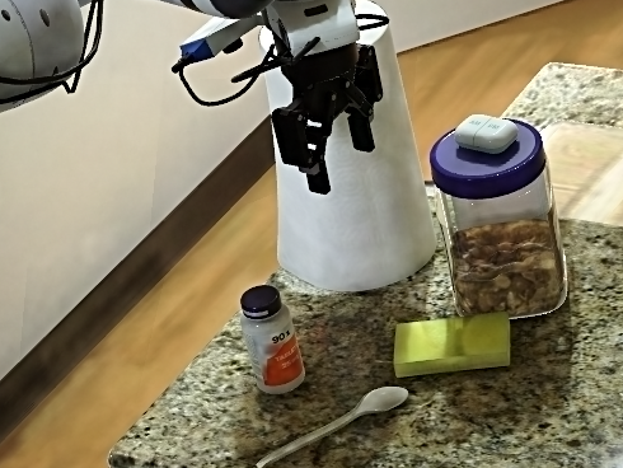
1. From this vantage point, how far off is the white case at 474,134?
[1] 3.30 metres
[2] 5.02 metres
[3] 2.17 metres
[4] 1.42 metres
3
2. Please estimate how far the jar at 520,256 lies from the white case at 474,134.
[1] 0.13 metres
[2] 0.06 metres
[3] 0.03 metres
1
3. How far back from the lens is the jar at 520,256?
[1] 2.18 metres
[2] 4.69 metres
1
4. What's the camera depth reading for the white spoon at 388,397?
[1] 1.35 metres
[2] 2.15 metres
2
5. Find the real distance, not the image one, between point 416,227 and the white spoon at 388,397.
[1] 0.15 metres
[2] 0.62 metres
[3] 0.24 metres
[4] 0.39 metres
3
